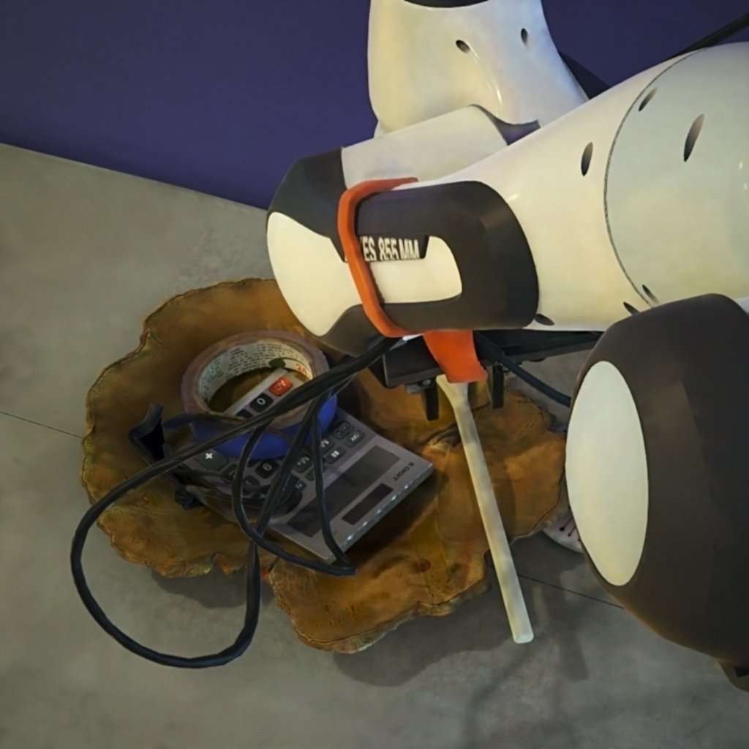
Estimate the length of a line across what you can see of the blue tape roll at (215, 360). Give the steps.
Real span ~ 9.0 cm
Edge pixels: (181, 387), (313, 343)
Span in pixels = sqrt((313 - 181)**2 + (387 - 343)**2) = 139 px
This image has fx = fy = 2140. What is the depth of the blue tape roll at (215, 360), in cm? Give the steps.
Distance = focal length * real span / span in pixels = 2140 * 9.0 / 139 = 138.6 cm
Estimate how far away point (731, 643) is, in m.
0.623
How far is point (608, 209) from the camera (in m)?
0.770
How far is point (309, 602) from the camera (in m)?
1.292
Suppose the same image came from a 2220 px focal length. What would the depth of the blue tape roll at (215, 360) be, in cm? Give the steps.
Distance = focal length * real span / span in pixels = 2220 * 9.0 / 139 = 143.7 cm
